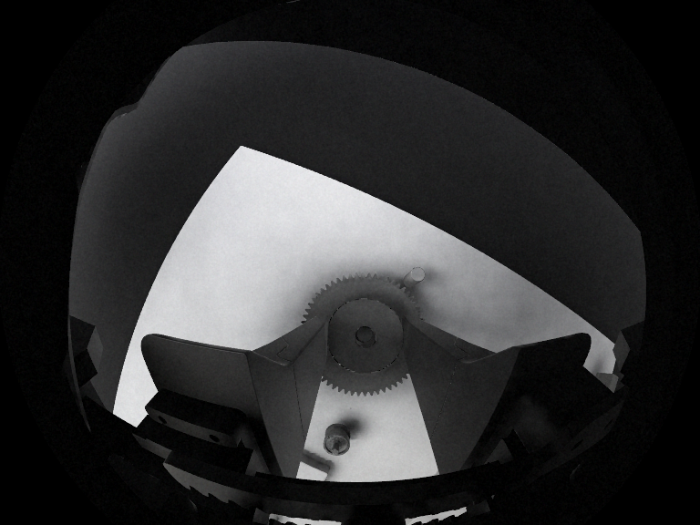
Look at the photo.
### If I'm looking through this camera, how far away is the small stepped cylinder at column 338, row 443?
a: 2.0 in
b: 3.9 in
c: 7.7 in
b: 3.9 in

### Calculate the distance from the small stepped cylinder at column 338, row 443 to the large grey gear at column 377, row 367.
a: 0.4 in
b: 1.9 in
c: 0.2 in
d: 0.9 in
b: 1.9 in

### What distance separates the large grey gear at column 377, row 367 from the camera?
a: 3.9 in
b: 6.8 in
a: 3.9 in

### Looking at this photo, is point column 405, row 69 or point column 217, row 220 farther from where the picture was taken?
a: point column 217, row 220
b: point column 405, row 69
b: point column 405, row 69

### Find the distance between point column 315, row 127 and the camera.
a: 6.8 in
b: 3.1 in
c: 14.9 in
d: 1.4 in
a: 6.8 in

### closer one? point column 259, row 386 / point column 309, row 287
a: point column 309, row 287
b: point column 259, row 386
b: point column 259, row 386

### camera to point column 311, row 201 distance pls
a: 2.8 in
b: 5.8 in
b: 5.8 in

